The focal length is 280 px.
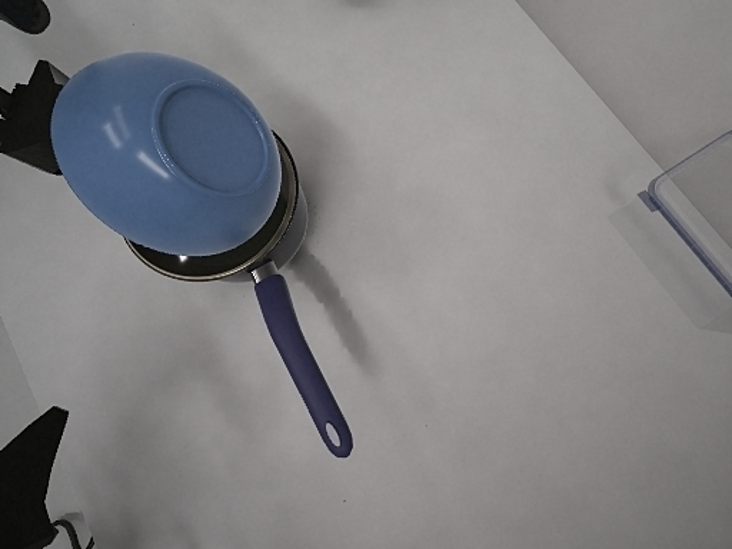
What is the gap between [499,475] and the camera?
11.34 inches

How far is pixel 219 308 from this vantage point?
0.32 metres

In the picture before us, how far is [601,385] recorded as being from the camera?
29.9cm

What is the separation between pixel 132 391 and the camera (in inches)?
12.12

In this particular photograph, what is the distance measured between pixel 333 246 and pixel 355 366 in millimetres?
140

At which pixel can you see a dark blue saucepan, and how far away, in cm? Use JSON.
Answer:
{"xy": [282, 329], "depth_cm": 22.2}

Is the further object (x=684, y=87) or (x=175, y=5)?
(x=175, y=5)

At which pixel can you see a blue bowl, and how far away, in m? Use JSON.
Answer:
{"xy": [162, 185], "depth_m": 0.141}

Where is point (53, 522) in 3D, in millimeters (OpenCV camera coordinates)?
(-358, 284, 316)

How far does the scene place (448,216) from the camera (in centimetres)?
33.1

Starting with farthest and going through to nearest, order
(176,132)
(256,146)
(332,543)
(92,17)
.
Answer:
1. (92,17)
2. (332,543)
3. (256,146)
4. (176,132)

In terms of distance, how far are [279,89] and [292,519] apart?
19.80 inches

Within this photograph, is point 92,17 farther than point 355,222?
Yes

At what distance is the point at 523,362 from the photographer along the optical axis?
30.4cm

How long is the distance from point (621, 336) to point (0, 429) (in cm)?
74.2

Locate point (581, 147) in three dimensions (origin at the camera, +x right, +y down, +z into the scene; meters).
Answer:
(0.266, -0.156, 0.341)

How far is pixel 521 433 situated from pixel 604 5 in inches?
18.58

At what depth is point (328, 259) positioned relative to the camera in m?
0.33

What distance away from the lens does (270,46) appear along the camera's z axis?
14.61 inches
